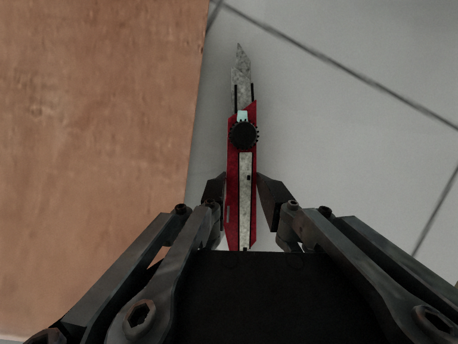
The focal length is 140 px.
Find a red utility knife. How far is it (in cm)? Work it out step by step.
Position in the image: (237, 174)
Edge pixels: (226, 146), (256, 147)
Size in pixels = sqrt((256 - 226)^2 + (147 - 146)^2) = 30 px
True size: about 2.6 cm
Distance from the camera = focal length * true size / size in pixels = 140 * 2.6 / 30 = 12.1 cm
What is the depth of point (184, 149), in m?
0.15
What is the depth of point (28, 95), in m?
0.15
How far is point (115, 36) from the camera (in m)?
0.14
